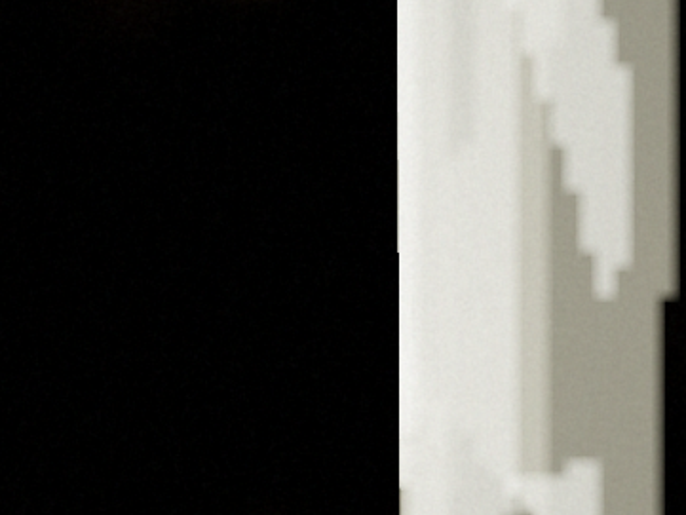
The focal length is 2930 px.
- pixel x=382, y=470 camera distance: 12 ft.
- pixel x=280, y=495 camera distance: 12 ft.
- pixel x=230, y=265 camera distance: 11 ft.
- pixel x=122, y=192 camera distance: 11 ft.
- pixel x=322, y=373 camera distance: 12 ft.
